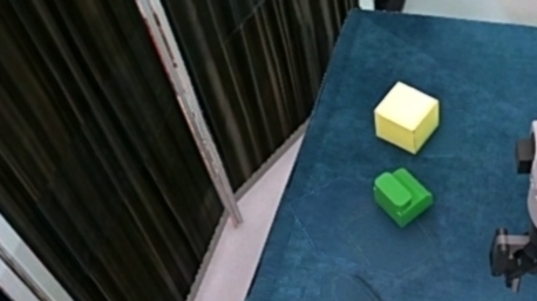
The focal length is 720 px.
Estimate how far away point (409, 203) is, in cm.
105.7
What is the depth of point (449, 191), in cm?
111.8
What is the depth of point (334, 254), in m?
1.058
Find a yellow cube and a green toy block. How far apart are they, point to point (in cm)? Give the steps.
Yellow cube: at (398, 127), depth ≈ 113.7 cm
Green toy block: at (391, 191), depth ≈ 106.1 cm
Offset in the image plane ≈ 8.8 cm
Depth offset = 113.7 − 106.1 = 7.6 cm
Straight-line distance = √(offset in the image plane² + depth offset²) = √(8.8² + 7.6²) = 11.6 cm
